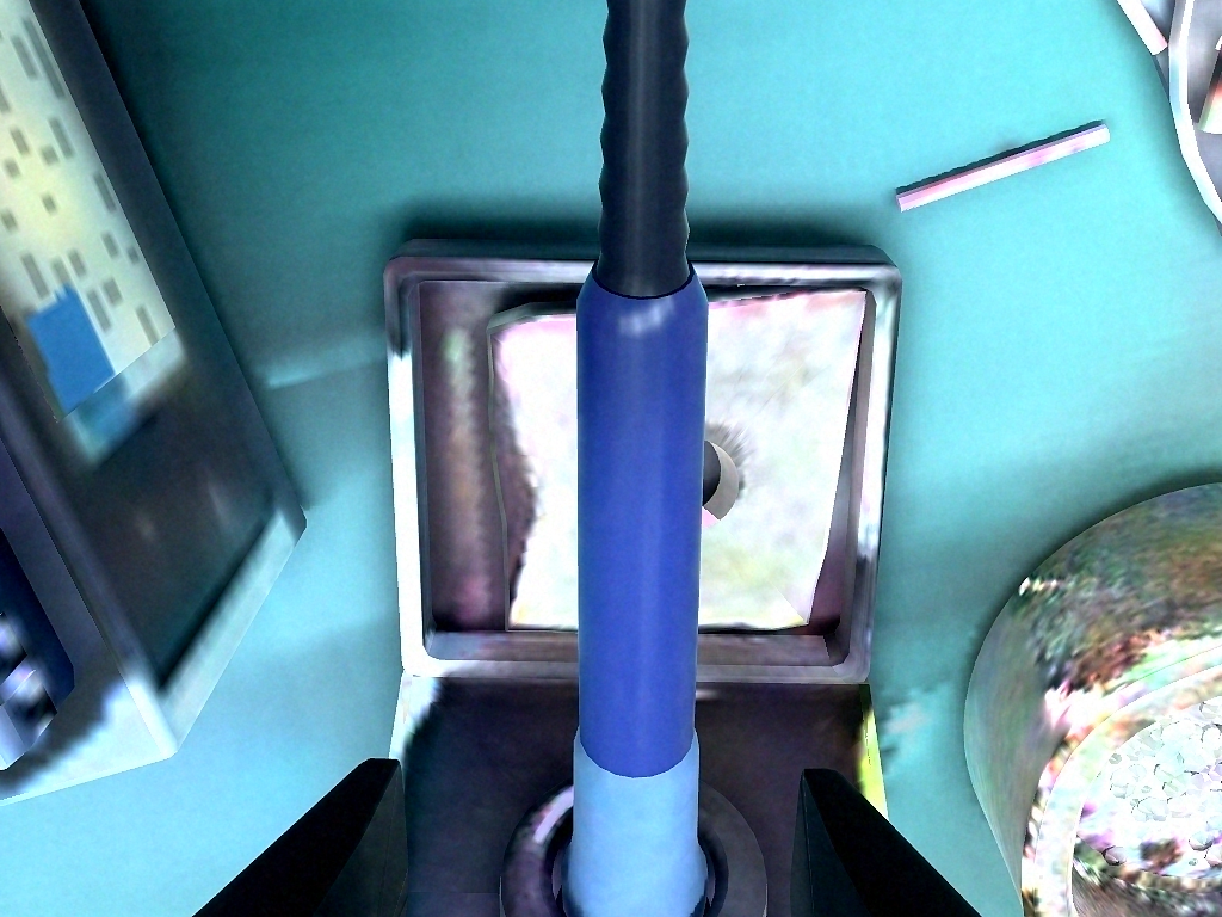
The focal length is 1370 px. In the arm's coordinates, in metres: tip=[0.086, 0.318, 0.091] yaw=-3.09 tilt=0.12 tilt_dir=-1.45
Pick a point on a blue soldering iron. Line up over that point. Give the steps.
Blue soldering iron: pixel (640, 426)
Spot straight below the gripper: (610, 566)
Error right in the image ≈ 0.003 m
Error up in the image ≈ 0.020 m
Image right, in the arm's axes = (cos(yaw), sin(yaw)) = (cos(-3.09), sin(-3.09)) = (-0.999, -0.052)
Image up, in the arm's axes = (-sin(yaw), cos(yaw)) = (0.052, -0.999)
Move = error right × image right + error up × image up = 0.003 × (-0.999, -0.052) + 0.020 × (0.052, -0.999) = (-0.002, -0.020) m
New position = tip + move = (0.086, 0.318) + (-0.002, -0.020) = (0.084, 0.298) m
Distance to move = √((-0.002)² + (-0.020)²) = 0.02010 m
Lined up already (within 0.02 m)? 0.02010 ≥ 0.02, so no
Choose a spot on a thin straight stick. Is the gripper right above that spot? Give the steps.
Thin straight stick: pixel (946, 186)
Spot straight below the gripper: (610, 566)
Error right in the image ≈ 0.055 m
Error up in the image ≈ 0.032 m
Image right, in the arm's axes = (cos(yaw), sin(yaw)) = (cos(-3.09), sin(-3.09)) = (-0.999, -0.052)
Image up, in the arm's axes = (-sin(yaw), cos(yaw)) = (0.052, -0.999)
Move = error right × image right + error up × image up = 0.055 × (-0.999, -0.052) + 0.032 × (0.052, -0.999) = (-0.053, -0.035) m
New position = tip + move = (0.086, 0.318) + (-0.053, -0.035) = (0.033, 0.283) m
Distance to move = √((-0.053)² + (-0.035)²) = 0.064 m
Lined up (within 0.02 m)? 0.064 ≥ 0.02, so no
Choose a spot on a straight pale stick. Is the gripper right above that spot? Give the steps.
Straight pale stick: pixel (1152, 30)
Spot straight below the gripper: (610, 566)
Error right in the image ≈ 0.085 m
Error up in the image ≈ 0.058 m
Image right, in the arm's axes = (cos(yaw), sin(yaw)) = (cos(-3.09), sin(-3.09)) = (-0.999, -0.052)
Image up, in the arm's axes = (-sin(yaw), cos(yaw)) = (0.052, -0.999)
Move = error right × image right + error up × image up = 0.085 × (-0.999, -0.052) + 0.058 × (0.052, -0.999) = (-0.082, -0.062) m
New position = tip + move = (0.086, 0.318) + (-0.082, -0.062) = (0.004, 0.256) m
Distance to move = √((-0.082)² + (-0.062)²) = 0.103 m
Lined up (within 0.02 m)? 0.103 ≥ 0.02, so no
